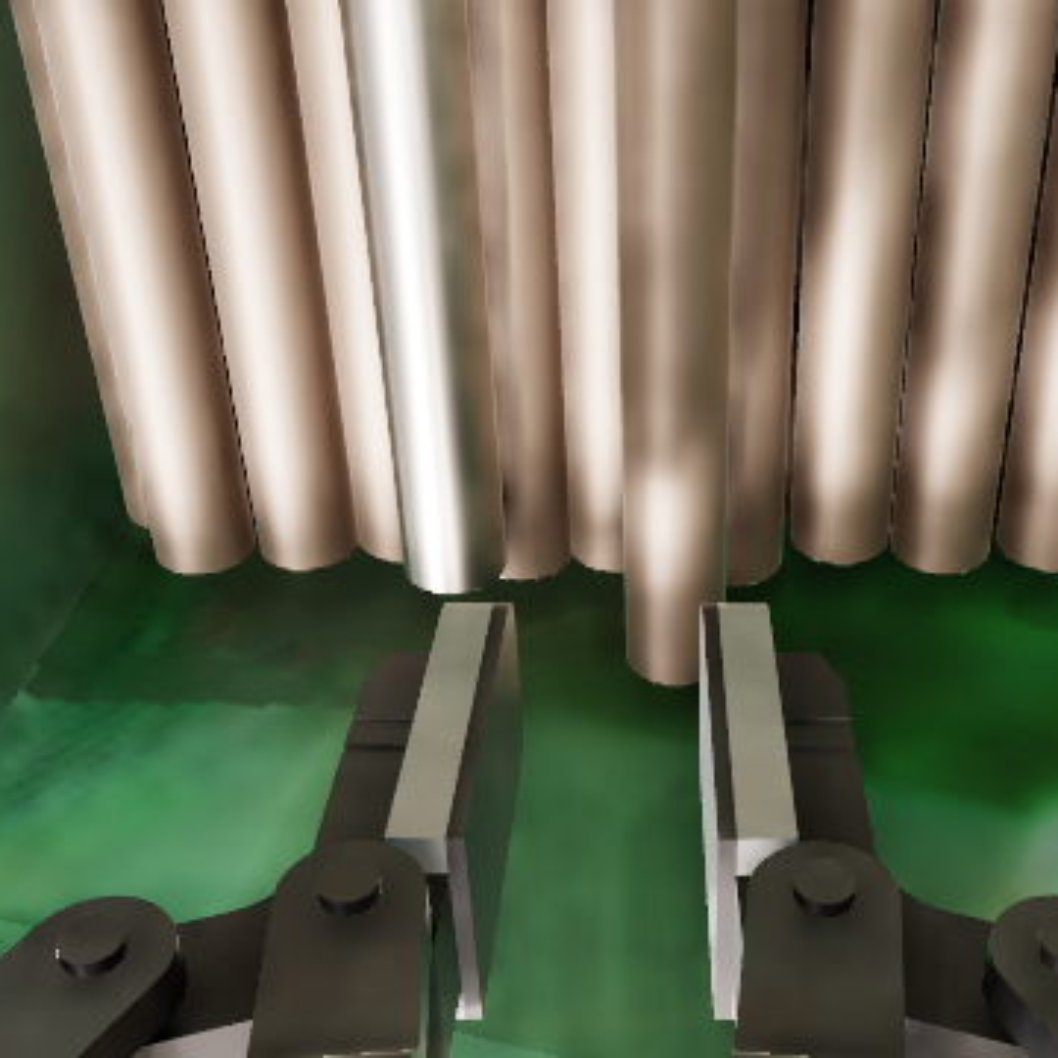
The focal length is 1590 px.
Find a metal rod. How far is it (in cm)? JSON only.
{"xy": [659, 166], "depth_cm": 16.0}
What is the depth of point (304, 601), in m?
0.222
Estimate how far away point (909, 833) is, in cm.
19.0
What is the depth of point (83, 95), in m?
0.166
